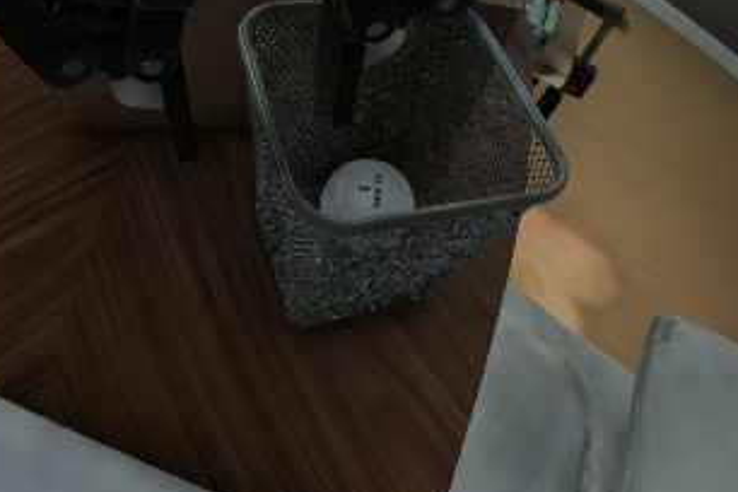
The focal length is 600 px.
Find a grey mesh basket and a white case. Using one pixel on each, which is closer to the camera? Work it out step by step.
Grey mesh basket: at (367, 288), depth ≈ 23.2 cm
White case: at (34, 478), depth ≈ 15.9 cm
Comparison: 15.9 < 23.2
Answer: white case
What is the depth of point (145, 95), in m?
0.14
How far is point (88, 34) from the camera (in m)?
0.11
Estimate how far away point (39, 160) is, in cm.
25.3
